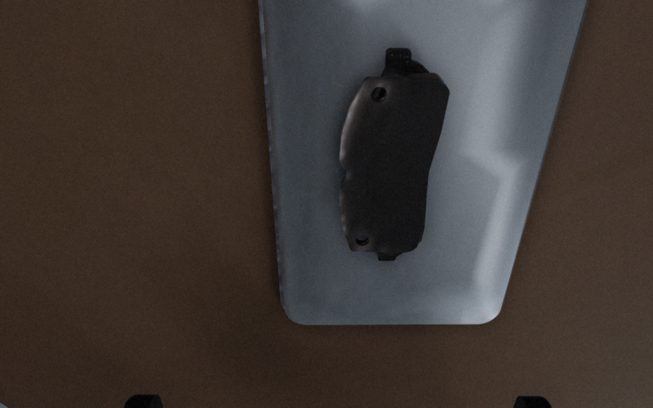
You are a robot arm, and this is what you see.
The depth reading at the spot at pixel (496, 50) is 20.5cm.
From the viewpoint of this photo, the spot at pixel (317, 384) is 35.9cm away.
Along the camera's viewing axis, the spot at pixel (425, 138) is 20.1cm out.
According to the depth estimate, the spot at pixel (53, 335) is 32.8cm from the camera.
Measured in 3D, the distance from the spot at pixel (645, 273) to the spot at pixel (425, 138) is 20.2cm.
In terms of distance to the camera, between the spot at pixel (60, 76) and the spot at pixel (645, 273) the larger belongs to the spot at pixel (645, 273).
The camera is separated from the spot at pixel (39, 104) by 23.5cm.
